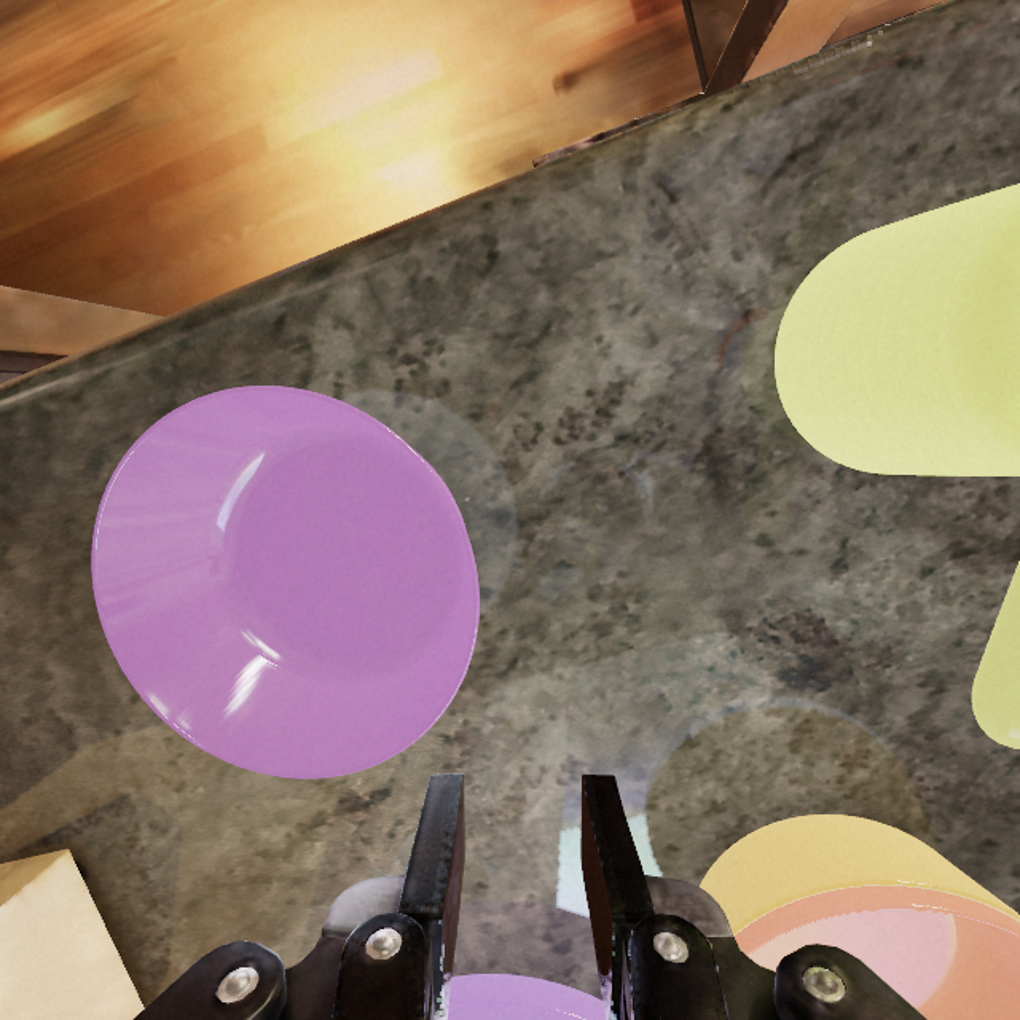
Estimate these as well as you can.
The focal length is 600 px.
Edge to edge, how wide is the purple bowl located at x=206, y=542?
~121 mm

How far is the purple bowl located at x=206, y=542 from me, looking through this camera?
~218 mm

